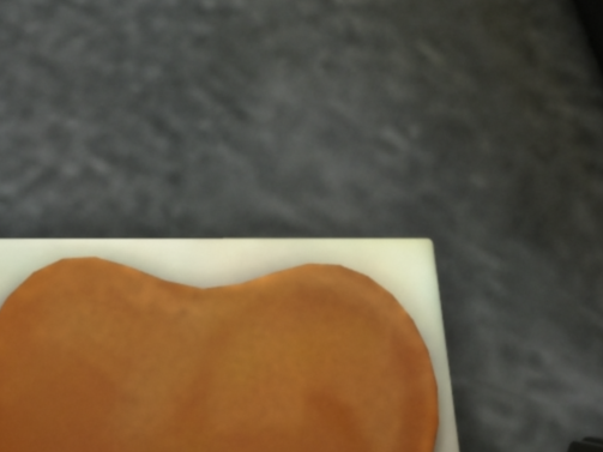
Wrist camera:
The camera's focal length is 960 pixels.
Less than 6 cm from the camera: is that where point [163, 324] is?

no

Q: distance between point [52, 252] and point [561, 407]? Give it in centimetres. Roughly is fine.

6 cm

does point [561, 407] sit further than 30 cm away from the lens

no

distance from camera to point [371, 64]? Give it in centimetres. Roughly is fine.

14 cm

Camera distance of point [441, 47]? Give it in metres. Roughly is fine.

0.14 m

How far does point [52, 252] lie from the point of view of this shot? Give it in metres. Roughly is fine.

0.10 m

